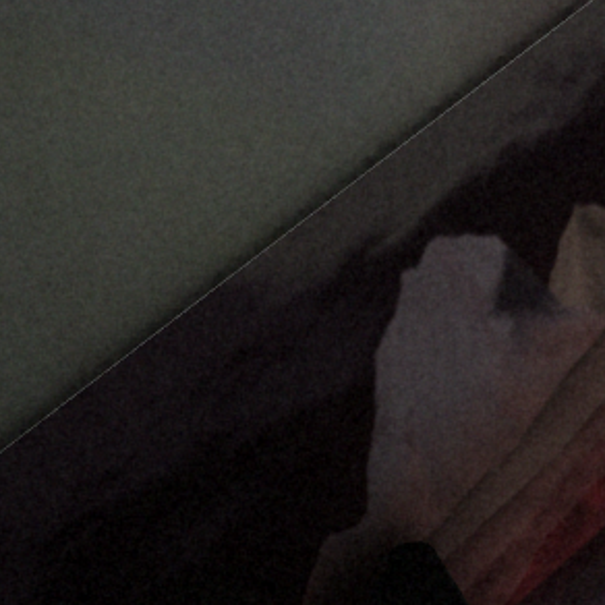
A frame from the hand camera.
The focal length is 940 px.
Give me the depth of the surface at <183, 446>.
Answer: Maybe 9.1 centimeters.
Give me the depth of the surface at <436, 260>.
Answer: Maybe 9.5 centimeters.
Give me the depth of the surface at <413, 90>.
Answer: Maybe 8.8 centimeters.
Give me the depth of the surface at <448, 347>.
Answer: Maybe 10.0 centimeters.
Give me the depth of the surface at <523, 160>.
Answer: Maybe 9.4 centimeters.
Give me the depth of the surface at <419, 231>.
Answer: Maybe 9.2 centimeters.
